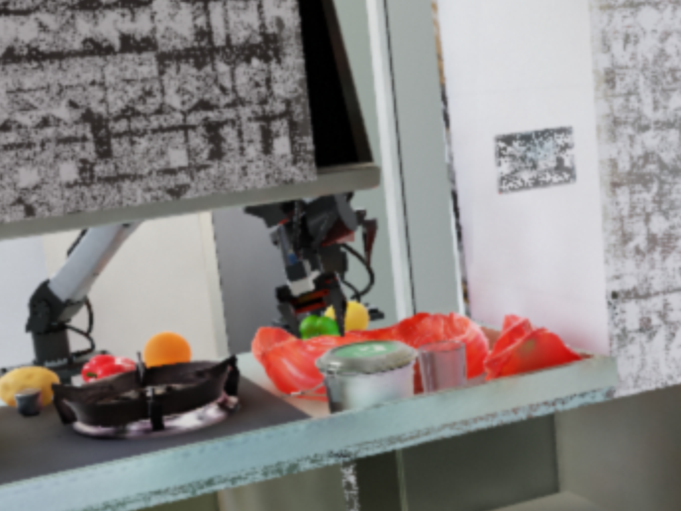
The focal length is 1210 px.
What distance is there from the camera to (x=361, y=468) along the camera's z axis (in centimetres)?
222.1

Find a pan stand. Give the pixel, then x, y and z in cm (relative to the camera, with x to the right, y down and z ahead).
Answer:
(109,416), at (-31.1, 21.8, 162.7)

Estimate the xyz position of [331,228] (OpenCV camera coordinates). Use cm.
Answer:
(-1.4, -4.0, 187.0)

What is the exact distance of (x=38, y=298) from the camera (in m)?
2.09

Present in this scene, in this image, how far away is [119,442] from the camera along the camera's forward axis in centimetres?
160.1

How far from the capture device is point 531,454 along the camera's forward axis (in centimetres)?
236.5

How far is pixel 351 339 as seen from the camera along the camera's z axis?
1707 millimetres

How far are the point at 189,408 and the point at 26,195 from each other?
43.3 cm

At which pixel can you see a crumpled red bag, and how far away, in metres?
(511, 353), 1.626 metres

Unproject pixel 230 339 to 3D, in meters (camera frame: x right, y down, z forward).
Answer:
(-0.282, 0.217, 3.103)

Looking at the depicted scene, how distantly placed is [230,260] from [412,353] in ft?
5.09

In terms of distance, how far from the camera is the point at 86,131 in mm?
1412

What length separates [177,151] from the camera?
4.604ft

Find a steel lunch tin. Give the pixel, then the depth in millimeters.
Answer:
[353,389], 1574 millimeters

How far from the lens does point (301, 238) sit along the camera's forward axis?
1.90 meters
